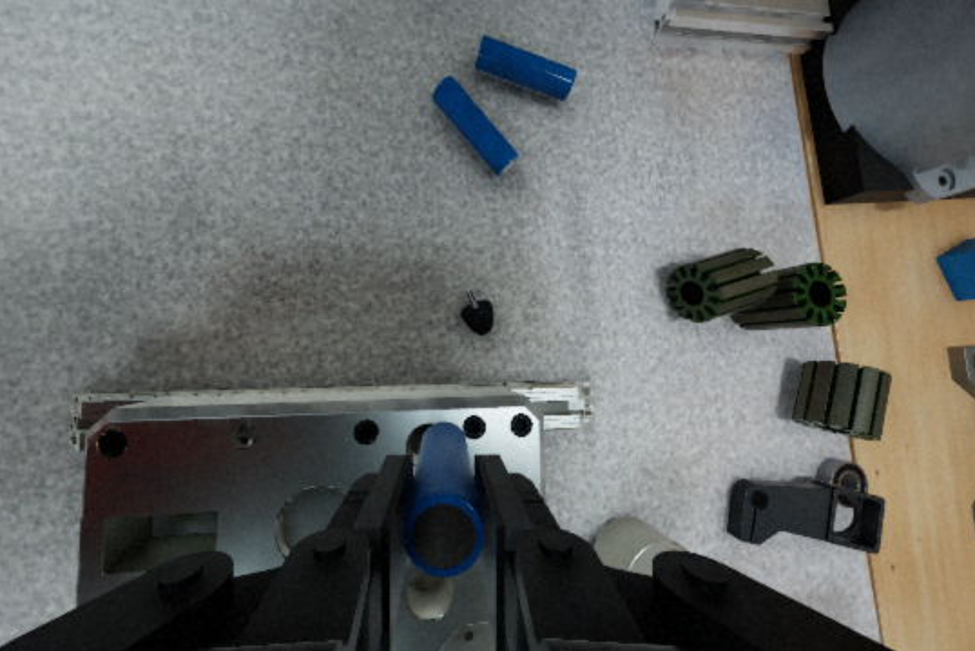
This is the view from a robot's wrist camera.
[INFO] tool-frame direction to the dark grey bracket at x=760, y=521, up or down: Down.
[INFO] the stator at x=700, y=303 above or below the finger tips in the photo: Above.
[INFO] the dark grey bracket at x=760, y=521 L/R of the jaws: Right.
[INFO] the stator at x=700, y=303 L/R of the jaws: Right.
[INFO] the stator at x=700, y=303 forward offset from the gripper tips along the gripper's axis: 12.4 centimeters.
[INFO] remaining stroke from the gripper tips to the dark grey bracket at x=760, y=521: 13.1 centimeters.
